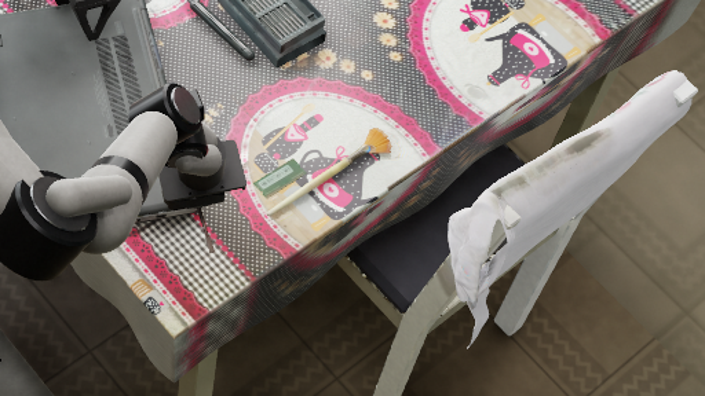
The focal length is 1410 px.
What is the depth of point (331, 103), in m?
1.987
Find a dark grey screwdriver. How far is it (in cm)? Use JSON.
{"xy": [249, 55], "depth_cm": 199.1}
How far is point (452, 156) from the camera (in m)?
2.014
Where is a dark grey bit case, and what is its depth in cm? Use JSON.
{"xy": [256, 36], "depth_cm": 200.1}
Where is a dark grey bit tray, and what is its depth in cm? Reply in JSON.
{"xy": [306, 15], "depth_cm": 202.4}
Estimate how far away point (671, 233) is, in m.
2.849
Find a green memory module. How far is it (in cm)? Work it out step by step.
Pixel: (280, 180)
Opposite edges: (260, 191), (300, 165)
Apparent size = √((300 − 260)² + (191 − 165)²) = 48 px
Actual size ≈ 6.8 cm
Distance = focal length × actual size / apparent size = 1410 × 6.8 / 48 = 199.8 cm
